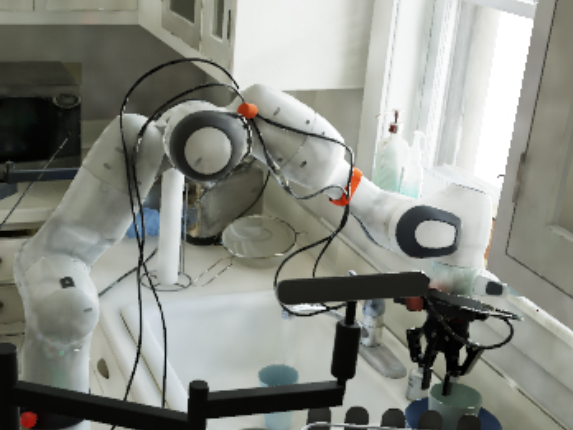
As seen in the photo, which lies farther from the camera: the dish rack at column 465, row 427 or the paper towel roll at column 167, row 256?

paper towel roll

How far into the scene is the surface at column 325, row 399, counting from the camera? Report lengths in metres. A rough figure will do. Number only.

1.1

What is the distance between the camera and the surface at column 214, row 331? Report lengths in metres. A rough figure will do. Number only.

2.2

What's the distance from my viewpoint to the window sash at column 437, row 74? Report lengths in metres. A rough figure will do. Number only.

2.1

